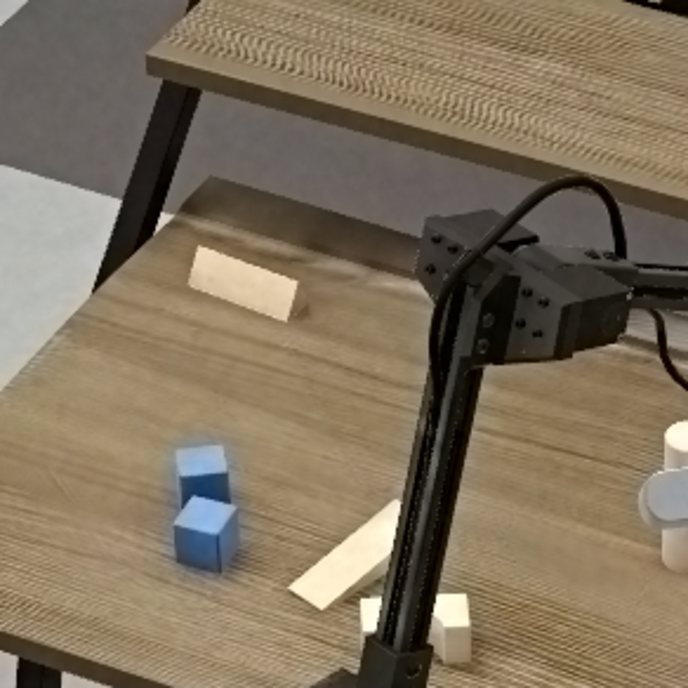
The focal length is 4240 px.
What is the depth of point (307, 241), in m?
2.724
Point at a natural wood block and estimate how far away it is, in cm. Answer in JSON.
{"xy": [314, 587], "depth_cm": 246.0}
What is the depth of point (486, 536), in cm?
250.9
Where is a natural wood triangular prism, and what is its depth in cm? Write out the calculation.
Position in the image: (286, 290)
Edge pixels: (193, 265), (303, 306)
Size in pixels = sqrt((303 - 193)^2 + (306 - 265)^2) = 117 px
Real size ≈ 7.8 cm
Distance from the camera = focal length * real size / size in pixels = 4240 * 7.8 / 117 = 282.7 cm
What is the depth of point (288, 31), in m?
2.666
